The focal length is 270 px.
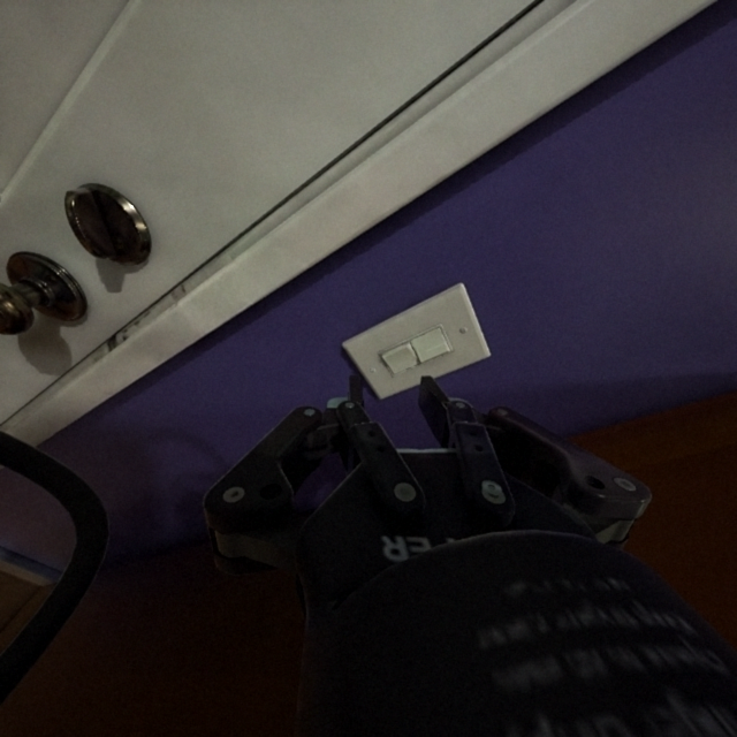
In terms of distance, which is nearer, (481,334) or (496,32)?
(496,32)

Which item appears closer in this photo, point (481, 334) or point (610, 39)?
point (610, 39)

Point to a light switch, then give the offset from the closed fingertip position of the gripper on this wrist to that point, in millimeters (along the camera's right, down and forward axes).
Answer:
(458, 327), offset (70, -51, 71)

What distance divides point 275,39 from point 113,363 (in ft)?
1.038

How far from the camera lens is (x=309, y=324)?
10.56 inches

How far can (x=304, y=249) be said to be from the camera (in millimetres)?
211

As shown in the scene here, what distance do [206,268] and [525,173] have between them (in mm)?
270

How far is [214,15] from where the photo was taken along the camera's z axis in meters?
0.161

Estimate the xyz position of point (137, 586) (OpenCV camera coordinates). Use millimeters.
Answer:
(-441, 417, 512)

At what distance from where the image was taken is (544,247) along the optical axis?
21.6cm

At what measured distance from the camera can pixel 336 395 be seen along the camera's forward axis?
315mm

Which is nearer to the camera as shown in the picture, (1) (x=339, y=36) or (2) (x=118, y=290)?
(1) (x=339, y=36)

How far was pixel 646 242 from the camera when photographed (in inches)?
8.21

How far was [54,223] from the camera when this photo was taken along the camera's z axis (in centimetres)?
23.4

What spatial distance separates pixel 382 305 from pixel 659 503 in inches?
11.53

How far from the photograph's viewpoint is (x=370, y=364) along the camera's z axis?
0.911 feet

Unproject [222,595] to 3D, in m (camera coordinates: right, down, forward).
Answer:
(-0.213, 0.333, 0.392)

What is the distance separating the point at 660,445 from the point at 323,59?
420mm
